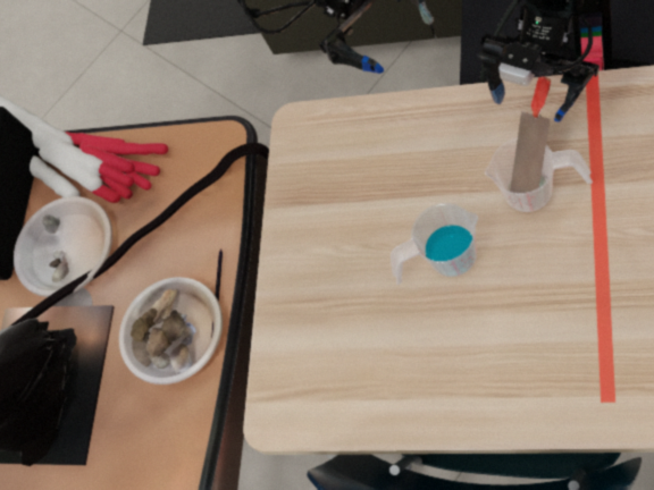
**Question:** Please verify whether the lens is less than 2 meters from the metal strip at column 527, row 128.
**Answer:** Yes.

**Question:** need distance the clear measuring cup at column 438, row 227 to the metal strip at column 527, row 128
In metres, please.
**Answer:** Roughly 0.20 meters.

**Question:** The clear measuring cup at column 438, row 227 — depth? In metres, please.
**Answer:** Roughly 1.47 meters.

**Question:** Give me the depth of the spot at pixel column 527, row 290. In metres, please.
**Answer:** Roughly 1.42 meters.

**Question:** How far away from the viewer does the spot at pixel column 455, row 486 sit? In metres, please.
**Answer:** Roughly 1.53 meters.

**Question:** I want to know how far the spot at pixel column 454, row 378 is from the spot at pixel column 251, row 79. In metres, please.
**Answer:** Roughly 1.49 meters.

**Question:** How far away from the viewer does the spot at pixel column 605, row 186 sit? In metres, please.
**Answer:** Roughly 1.45 meters.

